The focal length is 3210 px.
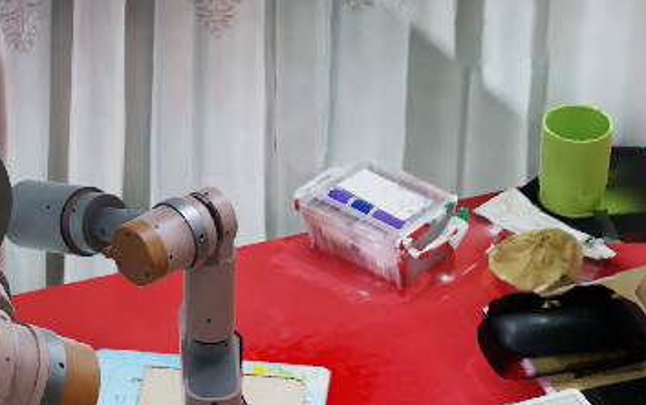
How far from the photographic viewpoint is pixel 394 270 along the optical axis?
3105 millimetres

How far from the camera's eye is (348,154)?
10.576ft

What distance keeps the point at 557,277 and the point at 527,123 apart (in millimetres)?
262

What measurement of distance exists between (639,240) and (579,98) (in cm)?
19.9

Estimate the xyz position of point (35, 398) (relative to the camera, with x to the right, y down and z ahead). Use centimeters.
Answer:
(-18.7, 12.8, 209.6)

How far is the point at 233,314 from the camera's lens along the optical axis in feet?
8.826

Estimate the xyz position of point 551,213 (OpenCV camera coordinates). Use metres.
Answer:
(0.230, 0.011, 3.226)

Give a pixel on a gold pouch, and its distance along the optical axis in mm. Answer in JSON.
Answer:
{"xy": [527, 251], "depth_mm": 3120}

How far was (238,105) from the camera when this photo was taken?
123.88 inches

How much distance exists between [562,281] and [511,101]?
0.258 m

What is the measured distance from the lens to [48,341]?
83.25 inches

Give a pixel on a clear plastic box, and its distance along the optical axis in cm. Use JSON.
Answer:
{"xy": [390, 250], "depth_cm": 308.8}

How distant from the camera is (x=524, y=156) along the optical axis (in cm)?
332.6

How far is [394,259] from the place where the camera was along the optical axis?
3.094 metres

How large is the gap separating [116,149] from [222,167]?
0.121 m

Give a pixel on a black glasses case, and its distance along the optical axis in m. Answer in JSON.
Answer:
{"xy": [560, 332], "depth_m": 2.977}

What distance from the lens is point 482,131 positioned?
328.7cm
